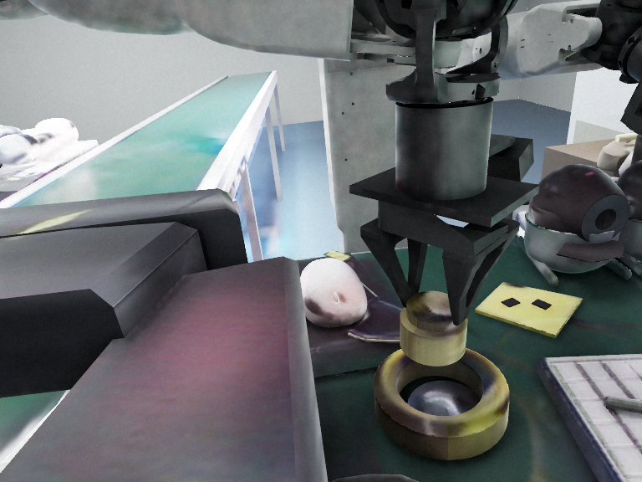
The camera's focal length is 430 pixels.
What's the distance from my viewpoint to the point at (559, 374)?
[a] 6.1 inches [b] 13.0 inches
b
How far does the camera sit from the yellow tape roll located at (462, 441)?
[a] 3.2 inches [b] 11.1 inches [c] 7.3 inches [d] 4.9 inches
b
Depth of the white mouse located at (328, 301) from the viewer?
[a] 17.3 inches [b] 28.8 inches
a
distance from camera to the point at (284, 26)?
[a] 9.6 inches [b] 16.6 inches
a
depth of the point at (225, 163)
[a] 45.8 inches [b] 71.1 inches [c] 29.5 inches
a
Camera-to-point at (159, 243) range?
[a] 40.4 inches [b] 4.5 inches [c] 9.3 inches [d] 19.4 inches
c
